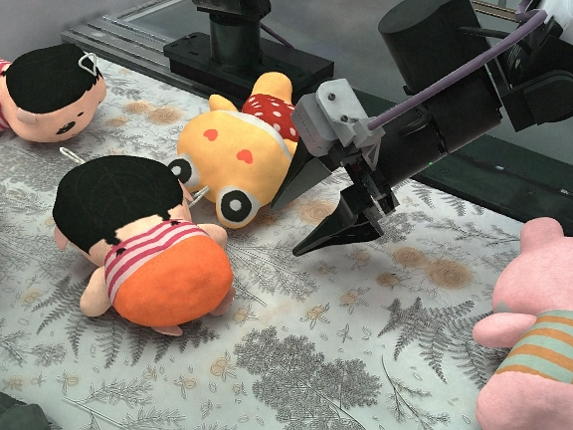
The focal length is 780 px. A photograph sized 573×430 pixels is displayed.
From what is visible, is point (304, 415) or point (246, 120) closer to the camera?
point (304, 415)

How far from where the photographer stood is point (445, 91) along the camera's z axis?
2.004ft

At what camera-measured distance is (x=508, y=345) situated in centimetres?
57.1

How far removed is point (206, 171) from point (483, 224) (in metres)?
0.274

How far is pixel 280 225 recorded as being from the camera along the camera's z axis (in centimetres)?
75.3

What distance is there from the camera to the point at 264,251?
2.363 feet

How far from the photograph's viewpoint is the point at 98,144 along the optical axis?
87.2 centimetres

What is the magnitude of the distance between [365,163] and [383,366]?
15.9 cm

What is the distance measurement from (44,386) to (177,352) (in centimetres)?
10.1

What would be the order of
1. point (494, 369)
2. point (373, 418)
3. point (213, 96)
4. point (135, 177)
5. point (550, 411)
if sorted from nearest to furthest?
point (550, 411) < point (373, 418) < point (494, 369) < point (135, 177) < point (213, 96)

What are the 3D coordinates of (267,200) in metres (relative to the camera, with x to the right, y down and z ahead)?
(-0.018, -0.014, 0.735)

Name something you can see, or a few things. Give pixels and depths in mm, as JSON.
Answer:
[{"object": "pink stuffed toy", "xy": [551, 322], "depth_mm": 545}, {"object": "stuffed doll", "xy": [188, 284], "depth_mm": 602}]

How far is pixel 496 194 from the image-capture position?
2.624 feet

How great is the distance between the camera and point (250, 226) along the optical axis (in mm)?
751

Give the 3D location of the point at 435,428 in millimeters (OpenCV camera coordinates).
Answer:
(107, 154, 556)

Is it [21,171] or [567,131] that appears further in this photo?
[567,131]

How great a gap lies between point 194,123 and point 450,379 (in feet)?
1.130

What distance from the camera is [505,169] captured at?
837 mm
